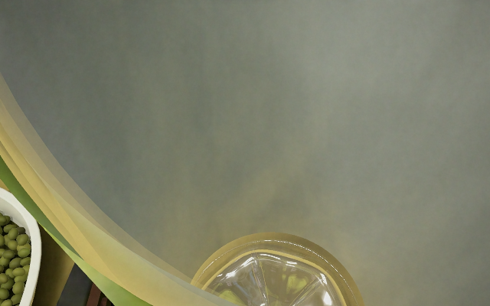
Input: What's the approach distance from the fingertips to the point at x=374, y=164 (mm)? Just the number.
Output: 15
Input: What's the approach distance from the fingertips to the point at x=351, y=14 (mm)? Just the number.
Output: 12
Input: What's the approach distance from the fingertips to the point at x=303, y=151 (mm)? Just the number.
Output: 24
Input: Compute the lateral displacement of the point at x=303, y=151 from the center of the fingertips. Measure in mm. Just the number. Positive means right.
Output: 4
Input: How far to the left or right of where the gripper is pointing is the point at x=374, y=164 (mm)? Just the number. Positive means right.
Output: 19
Input: How much lateral travel brings the tool tip in line with the point at x=351, y=14 (mm)? Just the number. Count right as positive.
Output: 7
